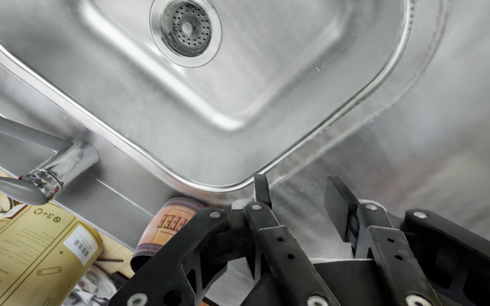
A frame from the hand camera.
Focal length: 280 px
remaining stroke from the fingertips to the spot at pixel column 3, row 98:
24.6 cm
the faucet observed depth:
34.4 cm
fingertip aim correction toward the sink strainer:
12.9 cm left and 11.6 cm up
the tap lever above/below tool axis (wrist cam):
7.1 cm down
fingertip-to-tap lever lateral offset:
29.8 cm left
